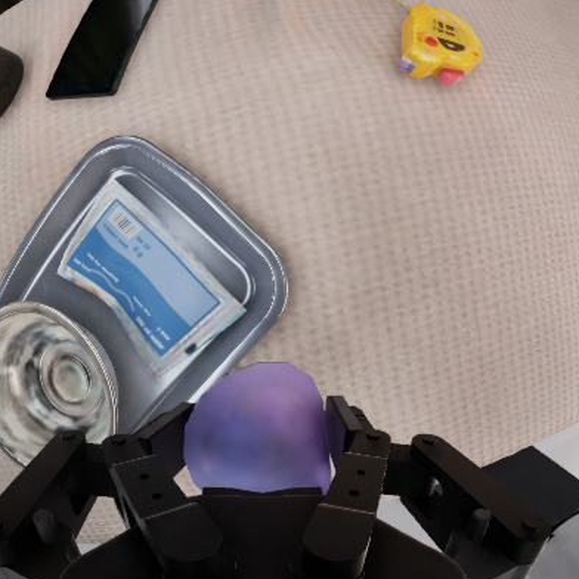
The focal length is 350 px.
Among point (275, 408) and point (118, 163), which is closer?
point (275, 408)

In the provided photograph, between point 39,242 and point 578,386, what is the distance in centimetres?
52.4

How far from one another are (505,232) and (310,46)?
0.223 metres

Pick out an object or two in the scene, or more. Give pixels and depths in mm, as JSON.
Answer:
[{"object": "black smartphone", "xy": [83, 76], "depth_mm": 222}, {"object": "yellow tape measure", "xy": [424, 28], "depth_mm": 217}]

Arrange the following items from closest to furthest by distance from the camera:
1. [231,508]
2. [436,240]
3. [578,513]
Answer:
[231,508] → [436,240] → [578,513]

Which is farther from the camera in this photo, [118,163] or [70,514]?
[118,163]

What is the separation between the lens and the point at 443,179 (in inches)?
9.98

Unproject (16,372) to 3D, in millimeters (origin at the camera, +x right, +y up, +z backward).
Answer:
(-226, -61, -219)

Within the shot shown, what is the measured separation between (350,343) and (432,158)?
16.2 centimetres

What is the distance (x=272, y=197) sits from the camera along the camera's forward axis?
245 millimetres

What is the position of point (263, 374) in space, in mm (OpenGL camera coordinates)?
(-10, -32, -129)

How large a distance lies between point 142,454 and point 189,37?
0.307 m

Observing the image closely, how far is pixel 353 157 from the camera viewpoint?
0.814 ft

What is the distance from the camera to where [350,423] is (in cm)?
11.7

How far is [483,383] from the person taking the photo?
10.33 inches

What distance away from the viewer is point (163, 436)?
0.105 m

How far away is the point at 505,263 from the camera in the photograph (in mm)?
260

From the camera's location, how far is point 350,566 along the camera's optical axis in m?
0.045
